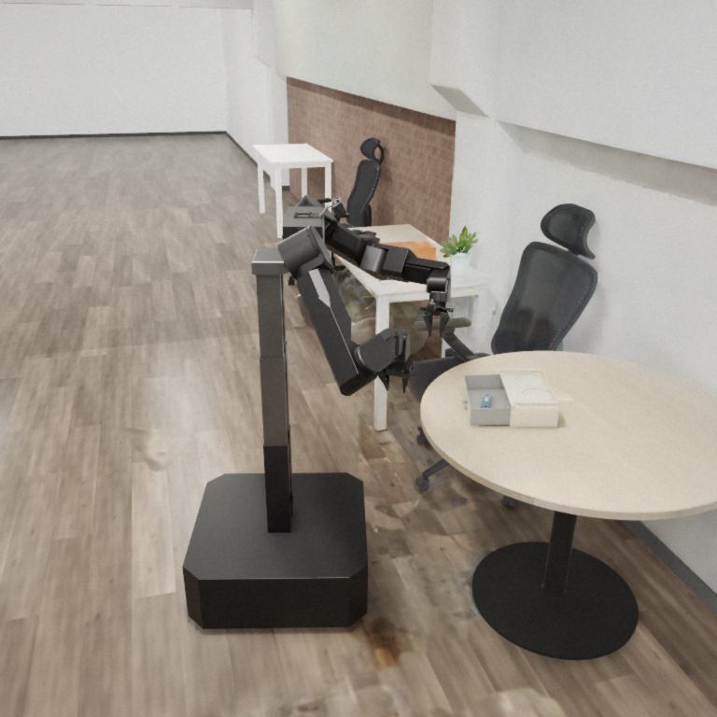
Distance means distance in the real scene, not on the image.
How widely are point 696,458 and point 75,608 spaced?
81.64 inches

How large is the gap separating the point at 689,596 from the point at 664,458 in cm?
85.2

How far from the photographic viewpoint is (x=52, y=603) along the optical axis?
2.491 m

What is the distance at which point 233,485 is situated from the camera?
274.5cm

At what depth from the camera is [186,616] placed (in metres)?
2.441

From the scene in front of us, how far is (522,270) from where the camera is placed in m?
3.248

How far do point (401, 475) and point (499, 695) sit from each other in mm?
1205

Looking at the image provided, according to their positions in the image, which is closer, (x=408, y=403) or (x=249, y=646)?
(x=249, y=646)

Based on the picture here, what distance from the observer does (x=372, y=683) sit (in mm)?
2194

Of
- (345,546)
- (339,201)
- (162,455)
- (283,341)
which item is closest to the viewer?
(339,201)

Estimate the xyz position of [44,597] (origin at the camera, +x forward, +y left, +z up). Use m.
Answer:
(2.520, 1.110, -0.843)

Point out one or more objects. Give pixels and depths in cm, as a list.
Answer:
- office chair (543, 327): 305.8 cm
- potted plant (458, 263): 345.4 cm
- drawer box (527, 409): 214.5 cm

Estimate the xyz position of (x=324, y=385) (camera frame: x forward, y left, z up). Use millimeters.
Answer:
(4075, 195, -152)

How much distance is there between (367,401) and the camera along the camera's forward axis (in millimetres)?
3892

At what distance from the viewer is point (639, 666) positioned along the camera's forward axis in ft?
7.432

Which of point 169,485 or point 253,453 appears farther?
point 253,453

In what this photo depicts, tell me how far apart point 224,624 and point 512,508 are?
130.5 cm

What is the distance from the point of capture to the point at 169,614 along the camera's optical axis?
8.032 feet
